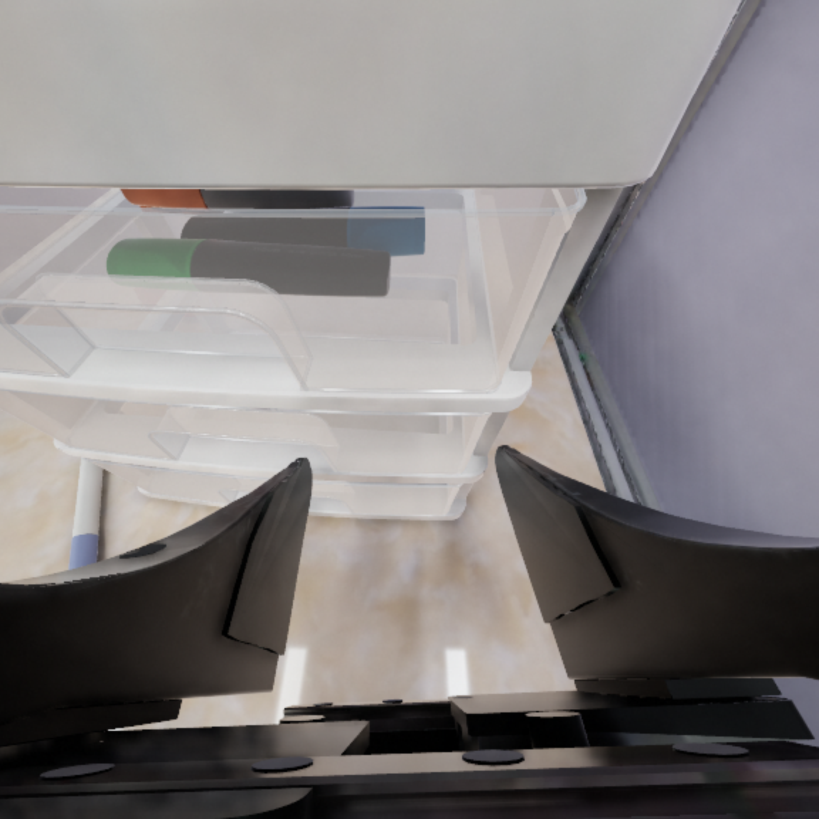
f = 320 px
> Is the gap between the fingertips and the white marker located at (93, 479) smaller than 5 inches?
No.
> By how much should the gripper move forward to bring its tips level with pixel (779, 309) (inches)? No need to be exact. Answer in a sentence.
For the fingertips to be even with pixel (779, 309), the arm must advance 3 inches.
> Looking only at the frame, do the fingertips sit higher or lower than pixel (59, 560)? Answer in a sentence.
The fingertips are higher in the frame.
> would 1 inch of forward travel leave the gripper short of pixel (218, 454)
No.
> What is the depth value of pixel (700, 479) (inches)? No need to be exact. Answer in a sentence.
The depth at pixel (700, 479) is 9 inches.
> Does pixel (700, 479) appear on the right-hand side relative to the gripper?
Yes.
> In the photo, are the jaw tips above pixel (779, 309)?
No.
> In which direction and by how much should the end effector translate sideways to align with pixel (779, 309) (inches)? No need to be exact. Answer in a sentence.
The lateral offset of pixel (779, 309) from the gripper fingertips is 9 inches right.
